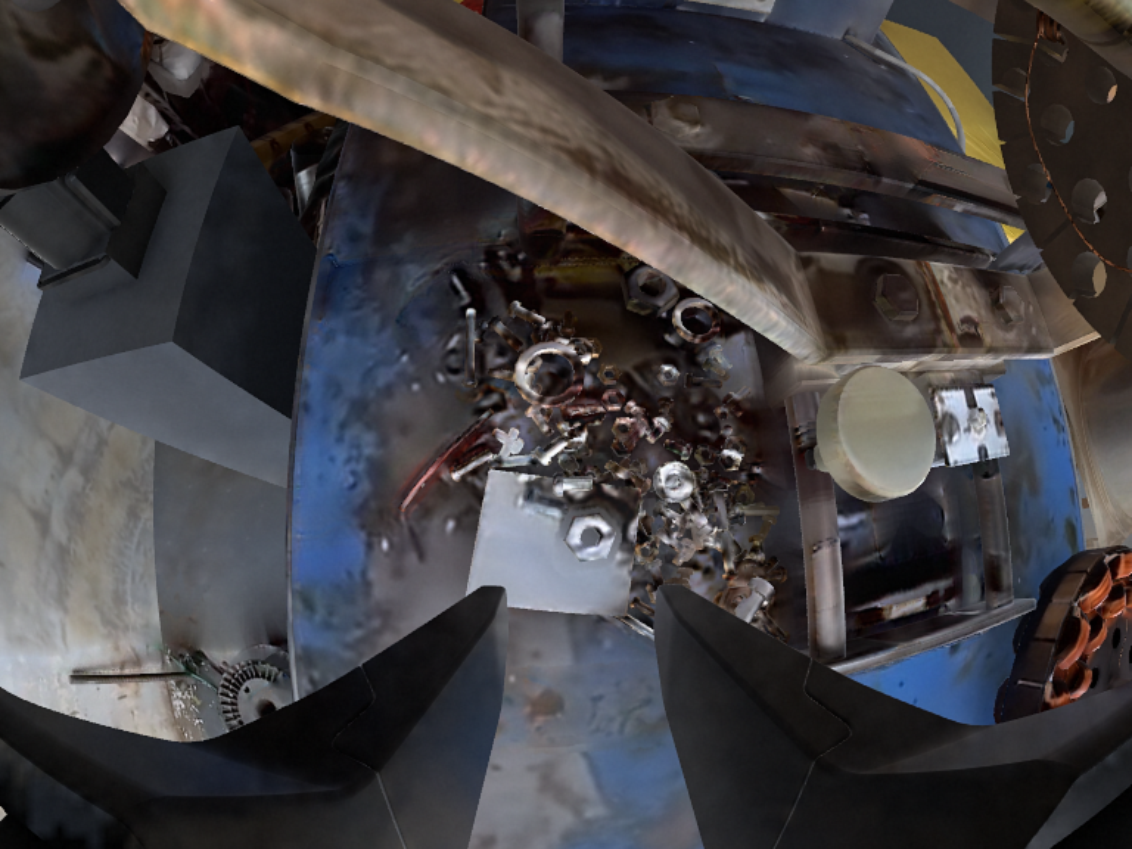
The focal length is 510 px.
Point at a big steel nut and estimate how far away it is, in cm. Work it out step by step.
Pixel: (640, 277)
Edges: (622, 279), (674, 305)
Span in the image = sqrt((674 - 622)**2 + (305 - 279)**2) = 58 px
True span ~ 2.1 cm
Depth = focal length * true span / span in the image = 510 * 2.1 / 58 = 18.5 cm
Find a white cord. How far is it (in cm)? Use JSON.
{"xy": [861, 44], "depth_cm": 24.3}
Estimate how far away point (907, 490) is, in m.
0.101
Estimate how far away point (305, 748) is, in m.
0.033
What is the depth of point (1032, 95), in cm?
6.8
